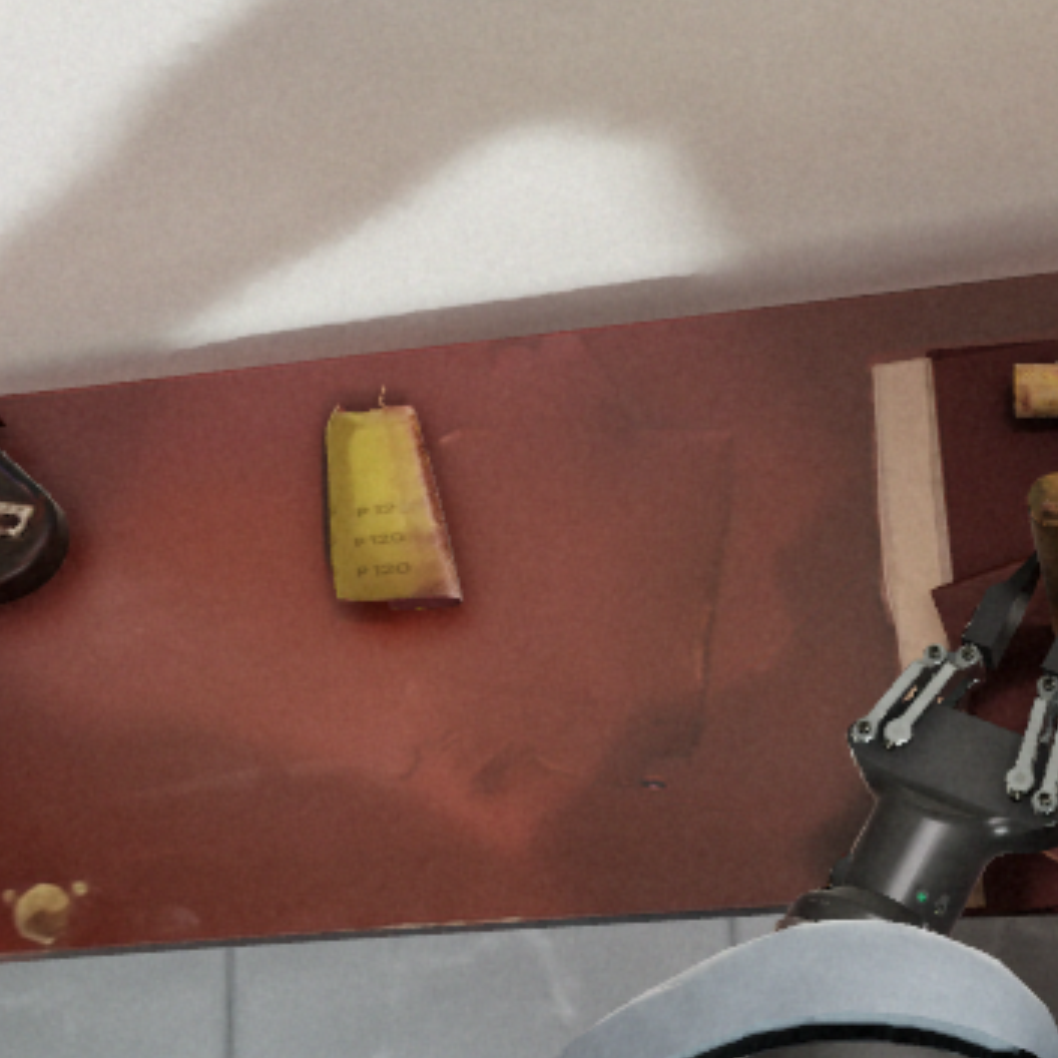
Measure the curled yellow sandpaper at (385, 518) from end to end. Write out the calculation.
Physical size ≈ 9.8 cm
Edge pixels: (368, 412), (401, 610)
Size in pixels = √((401 - 368)² + (610 - 412)²) = 201 px
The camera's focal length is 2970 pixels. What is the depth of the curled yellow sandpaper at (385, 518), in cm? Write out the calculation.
Distance = focal length × physical size / size in pixels = 2970 × 9.8 / 201 = 144.8 cm
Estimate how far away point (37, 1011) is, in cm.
207.9
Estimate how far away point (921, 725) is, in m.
1.19
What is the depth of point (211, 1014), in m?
2.05
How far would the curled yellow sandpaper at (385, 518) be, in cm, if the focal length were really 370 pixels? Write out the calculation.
Distance = focal length × physical size / size in pixels = 370 × 9.8 / 201 = 18.0 cm
